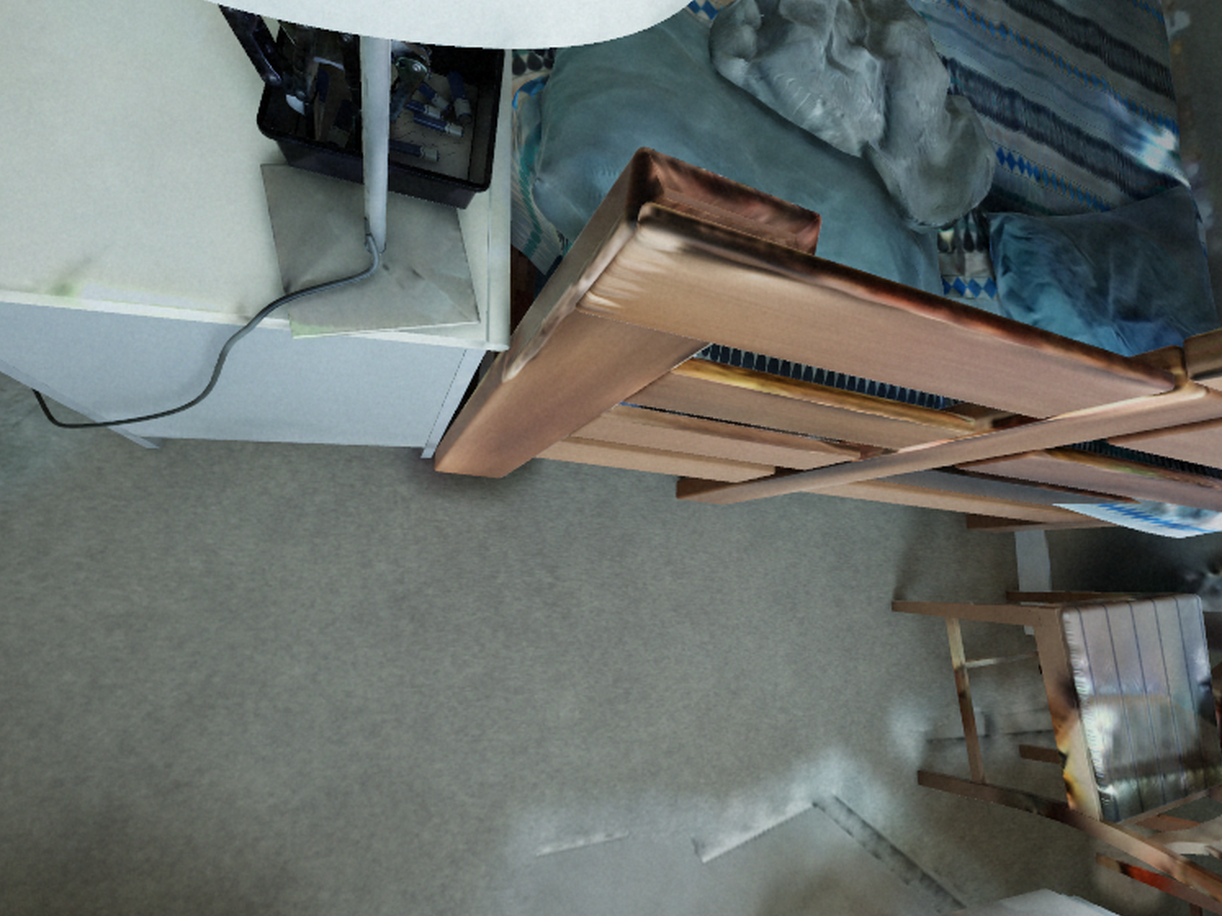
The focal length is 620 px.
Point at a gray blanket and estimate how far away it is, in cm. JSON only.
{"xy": [882, 107], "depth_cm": 80.3}
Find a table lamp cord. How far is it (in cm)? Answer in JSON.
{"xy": [223, 354], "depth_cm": 52.8}
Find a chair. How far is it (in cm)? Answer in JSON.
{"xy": [1149, 736], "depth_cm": 123.9}
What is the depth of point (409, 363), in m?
0.632
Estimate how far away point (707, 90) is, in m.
0.711
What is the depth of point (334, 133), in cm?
51.5
